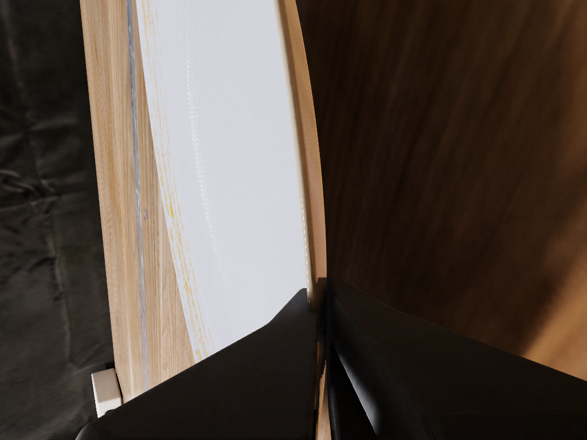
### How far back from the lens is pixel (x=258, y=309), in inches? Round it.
Roughly 8 in.

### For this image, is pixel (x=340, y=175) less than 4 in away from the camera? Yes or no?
no

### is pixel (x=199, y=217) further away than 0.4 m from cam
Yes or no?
no

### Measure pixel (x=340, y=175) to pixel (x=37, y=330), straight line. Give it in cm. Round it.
About 95 cm.

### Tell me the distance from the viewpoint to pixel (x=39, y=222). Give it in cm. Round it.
The depth is 85 cm.

